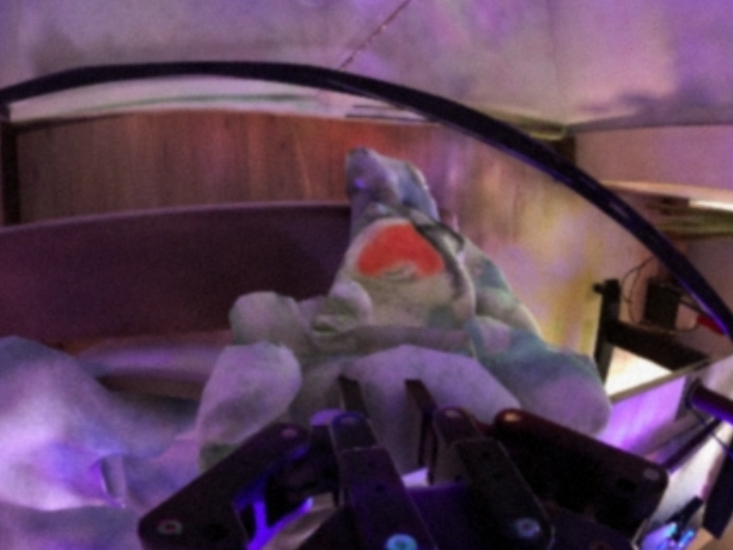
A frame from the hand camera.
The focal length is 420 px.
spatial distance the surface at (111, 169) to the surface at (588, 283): 60.3 inches
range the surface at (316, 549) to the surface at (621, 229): 66.6 inches
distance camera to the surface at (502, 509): 2.9 inches
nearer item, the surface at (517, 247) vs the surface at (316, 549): the surface at (316, 549)
